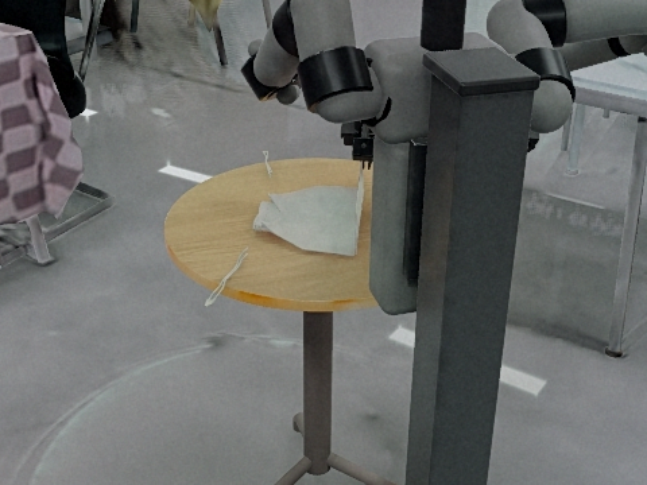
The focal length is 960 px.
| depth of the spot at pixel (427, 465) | 5 ft |
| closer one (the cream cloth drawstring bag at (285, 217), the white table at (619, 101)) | the cream cloth drawstring bag |
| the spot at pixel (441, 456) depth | 5 ft |
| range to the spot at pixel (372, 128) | 4 ft |
